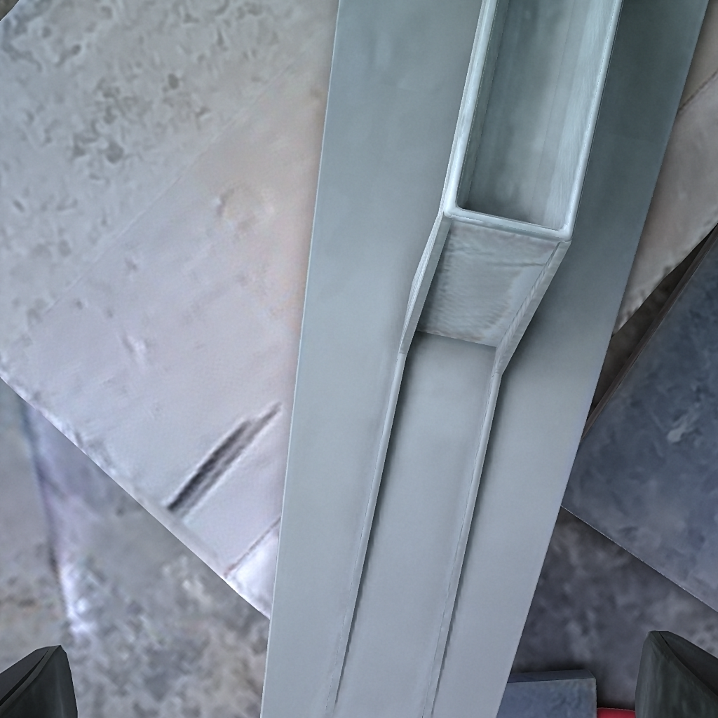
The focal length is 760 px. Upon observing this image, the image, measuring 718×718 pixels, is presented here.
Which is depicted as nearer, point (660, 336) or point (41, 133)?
point (41, 133)

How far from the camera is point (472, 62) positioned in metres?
0.18

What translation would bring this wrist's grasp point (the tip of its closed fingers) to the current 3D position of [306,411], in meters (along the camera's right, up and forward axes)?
(-0.015, 0.025, 0.129)

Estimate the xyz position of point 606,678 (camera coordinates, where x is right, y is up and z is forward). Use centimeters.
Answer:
(10.1, -13.1, 30.9)

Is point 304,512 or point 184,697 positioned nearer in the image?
point 304,512

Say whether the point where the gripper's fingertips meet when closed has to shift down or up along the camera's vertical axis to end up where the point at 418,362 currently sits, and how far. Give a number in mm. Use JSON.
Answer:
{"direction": "up", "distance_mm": 40}

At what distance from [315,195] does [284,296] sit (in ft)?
0.10

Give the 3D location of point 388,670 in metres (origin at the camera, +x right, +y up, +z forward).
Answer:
(0.009, -0.092, 0.224)

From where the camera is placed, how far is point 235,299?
0.23 meters

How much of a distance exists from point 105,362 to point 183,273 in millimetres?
35

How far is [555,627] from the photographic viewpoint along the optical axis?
30.9cm

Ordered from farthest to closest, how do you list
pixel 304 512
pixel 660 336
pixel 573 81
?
1. pixel 660 336
2. pixel 304 512
3. pixel 573 81

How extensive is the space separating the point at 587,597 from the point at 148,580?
0.18 m

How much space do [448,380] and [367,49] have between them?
10.1 cm

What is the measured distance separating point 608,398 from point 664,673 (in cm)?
22.6

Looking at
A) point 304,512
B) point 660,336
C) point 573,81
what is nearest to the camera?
point 573,81

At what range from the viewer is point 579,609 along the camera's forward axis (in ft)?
1.01

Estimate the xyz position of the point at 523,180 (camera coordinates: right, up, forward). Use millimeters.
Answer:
(43, 46, 196)

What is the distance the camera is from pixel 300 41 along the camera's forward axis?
22.7 cm

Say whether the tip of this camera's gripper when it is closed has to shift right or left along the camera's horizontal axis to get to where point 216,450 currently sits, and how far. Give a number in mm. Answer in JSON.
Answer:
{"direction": "left", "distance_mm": 42}

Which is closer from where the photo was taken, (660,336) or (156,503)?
(156,503)

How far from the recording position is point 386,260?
22.4 centimetres

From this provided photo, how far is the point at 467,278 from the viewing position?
0.20 m

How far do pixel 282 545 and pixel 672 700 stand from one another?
151mm

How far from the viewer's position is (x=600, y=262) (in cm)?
22.6

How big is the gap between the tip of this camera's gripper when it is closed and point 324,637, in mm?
136

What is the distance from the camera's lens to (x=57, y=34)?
0.22 m
